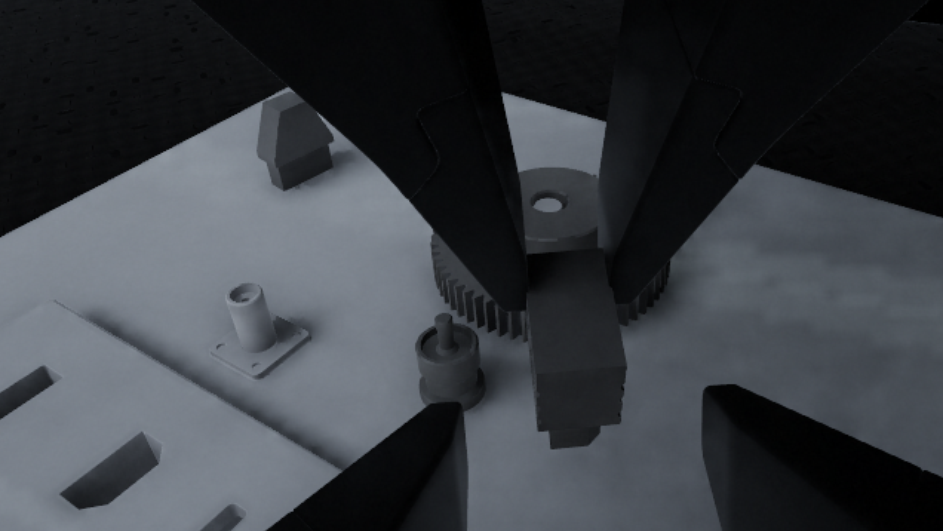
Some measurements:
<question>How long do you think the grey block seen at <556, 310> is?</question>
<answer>roughly 3.1 cm</answer>
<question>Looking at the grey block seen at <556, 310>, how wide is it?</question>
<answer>roughly 1.3 cm</answer>
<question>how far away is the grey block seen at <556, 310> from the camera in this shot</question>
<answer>roughly 11.8 cm</answer>
